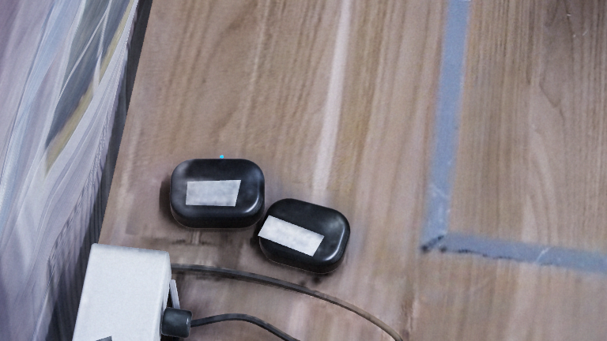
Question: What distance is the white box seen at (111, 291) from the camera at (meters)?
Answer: 1.35 m

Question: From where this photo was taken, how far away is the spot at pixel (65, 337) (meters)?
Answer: 1.50 m

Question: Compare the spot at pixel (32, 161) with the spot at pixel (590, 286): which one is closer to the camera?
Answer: The spot at pixel (32, 161)

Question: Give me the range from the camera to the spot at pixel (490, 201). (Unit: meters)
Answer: 1.44 m

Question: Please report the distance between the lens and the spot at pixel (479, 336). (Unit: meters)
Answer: 1.38 m

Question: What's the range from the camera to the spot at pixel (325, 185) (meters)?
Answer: 1.44 m

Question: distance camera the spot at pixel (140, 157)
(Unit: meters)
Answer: 1.46 m

